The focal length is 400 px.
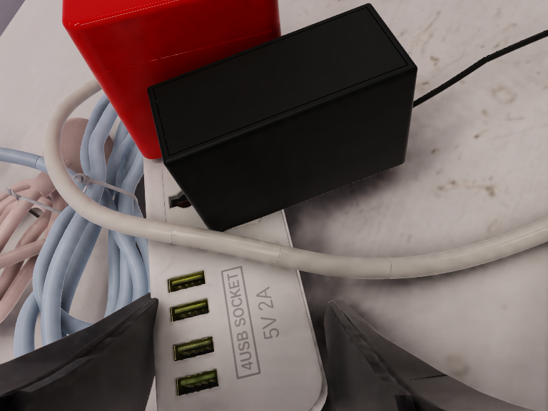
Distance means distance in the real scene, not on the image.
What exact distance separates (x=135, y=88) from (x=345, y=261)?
8.5 cm

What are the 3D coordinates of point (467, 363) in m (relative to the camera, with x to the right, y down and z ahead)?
(0.060, 0.049, 0.126)

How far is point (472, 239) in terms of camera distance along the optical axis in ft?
0.455

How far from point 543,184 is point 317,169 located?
7.7 cm

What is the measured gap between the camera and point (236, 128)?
0.344 feet

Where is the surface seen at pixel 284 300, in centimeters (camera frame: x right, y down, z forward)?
(0.3, 3.0, 12.6)

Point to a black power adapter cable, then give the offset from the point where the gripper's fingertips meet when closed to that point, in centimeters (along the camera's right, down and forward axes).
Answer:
(426, 96), offset (6.3, -6.7, 0.0)

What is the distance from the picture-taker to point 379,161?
0.135 m

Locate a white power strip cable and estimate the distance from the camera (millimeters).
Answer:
[443, 262], 128 millimeters

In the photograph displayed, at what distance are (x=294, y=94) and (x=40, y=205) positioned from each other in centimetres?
16.4

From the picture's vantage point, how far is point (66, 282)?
0.178 m

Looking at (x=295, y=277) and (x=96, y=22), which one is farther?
(x=295, y=277)

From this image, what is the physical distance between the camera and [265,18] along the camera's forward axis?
0.384 ft

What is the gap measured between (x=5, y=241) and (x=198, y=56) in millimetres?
148

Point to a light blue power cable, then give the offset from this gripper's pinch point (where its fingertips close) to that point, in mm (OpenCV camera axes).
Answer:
[20,158], offset (-113, -53, 58)

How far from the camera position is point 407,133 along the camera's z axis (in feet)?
0.414

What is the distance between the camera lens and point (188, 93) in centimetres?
11.4

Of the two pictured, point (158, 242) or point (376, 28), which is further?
point (158, 242)

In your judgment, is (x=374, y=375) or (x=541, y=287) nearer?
(x=374, y=375)

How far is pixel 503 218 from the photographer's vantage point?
0.137 m
